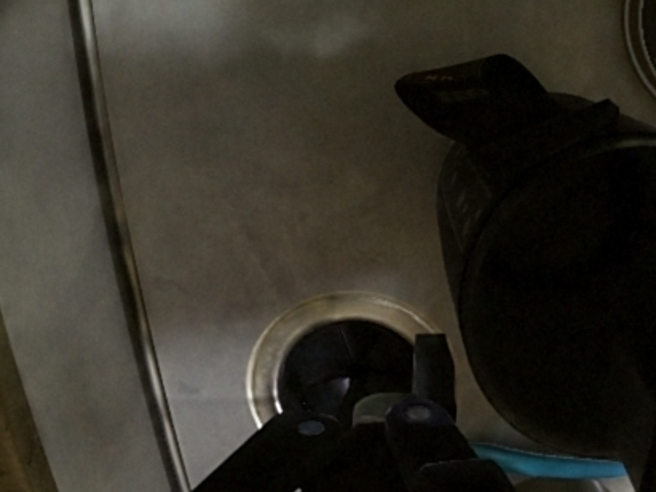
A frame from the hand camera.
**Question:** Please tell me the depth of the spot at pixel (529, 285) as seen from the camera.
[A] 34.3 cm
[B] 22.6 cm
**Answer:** A

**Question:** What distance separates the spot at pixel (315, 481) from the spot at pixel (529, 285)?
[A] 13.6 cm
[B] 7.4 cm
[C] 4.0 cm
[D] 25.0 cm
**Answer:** D

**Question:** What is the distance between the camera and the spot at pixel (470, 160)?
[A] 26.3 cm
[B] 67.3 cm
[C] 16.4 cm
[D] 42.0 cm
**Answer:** A

